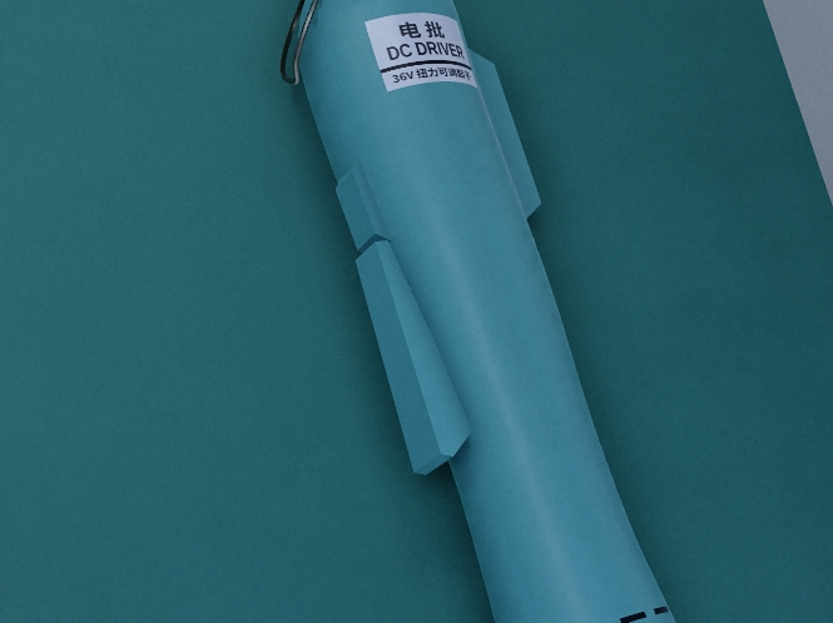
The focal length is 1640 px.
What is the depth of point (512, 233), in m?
0.337
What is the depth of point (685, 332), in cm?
37.6
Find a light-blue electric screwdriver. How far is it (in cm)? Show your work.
Location: (432, 173)
Endpoints: (374, 330), (545, 273)
Span in the image = sqrt((545 - 374)^2 + (330 - 273)^2) = 180 px
True span ≈ 3.7 cm
Depth = focal length * true span / span in the image = 1640 * 3.7 / 180 = 33.7 cm
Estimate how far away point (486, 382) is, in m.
0.324
